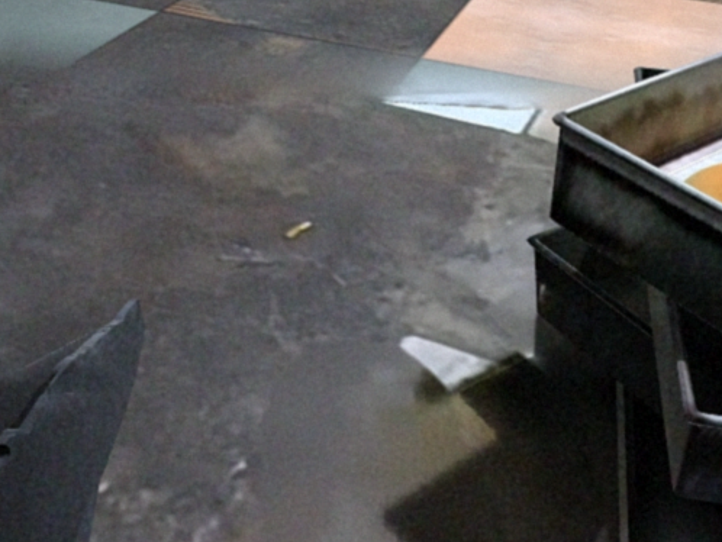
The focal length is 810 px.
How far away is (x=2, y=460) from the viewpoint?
0.250ft

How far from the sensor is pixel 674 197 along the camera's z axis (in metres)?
0.399

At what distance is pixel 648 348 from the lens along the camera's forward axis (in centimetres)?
53.3

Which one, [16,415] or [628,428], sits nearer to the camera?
[16,415]

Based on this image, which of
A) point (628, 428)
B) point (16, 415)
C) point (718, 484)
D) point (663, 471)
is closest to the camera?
point (16, 415)

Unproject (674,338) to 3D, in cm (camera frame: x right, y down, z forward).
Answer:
(16.2, 3.5, 40.8)

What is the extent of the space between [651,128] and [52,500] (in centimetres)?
48.8

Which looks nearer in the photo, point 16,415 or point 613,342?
point 16,415

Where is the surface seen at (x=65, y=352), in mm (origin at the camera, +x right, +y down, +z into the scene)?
(-36, 10, 101)

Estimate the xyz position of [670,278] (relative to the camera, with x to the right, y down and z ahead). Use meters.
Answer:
(0.165, 0.004, 0.423)

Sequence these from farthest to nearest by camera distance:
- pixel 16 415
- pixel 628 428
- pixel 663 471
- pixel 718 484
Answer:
pixel 663 471, pixel 628 428, pixel 718 484, pixel 16 415

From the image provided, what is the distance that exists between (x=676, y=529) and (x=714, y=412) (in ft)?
0.490

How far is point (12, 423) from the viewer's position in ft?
0.267

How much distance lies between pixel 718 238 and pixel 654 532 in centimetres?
27.3

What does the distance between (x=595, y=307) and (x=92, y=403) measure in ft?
1.668

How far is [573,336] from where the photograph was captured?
60.9 centimetres

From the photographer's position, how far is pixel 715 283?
398 millimetres

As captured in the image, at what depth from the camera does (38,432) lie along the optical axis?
0.276 feet

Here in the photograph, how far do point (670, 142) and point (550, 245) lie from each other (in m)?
0.123

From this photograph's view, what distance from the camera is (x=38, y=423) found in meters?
0.084

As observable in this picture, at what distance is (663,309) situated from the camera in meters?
0.472

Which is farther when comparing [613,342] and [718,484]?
[613,342]
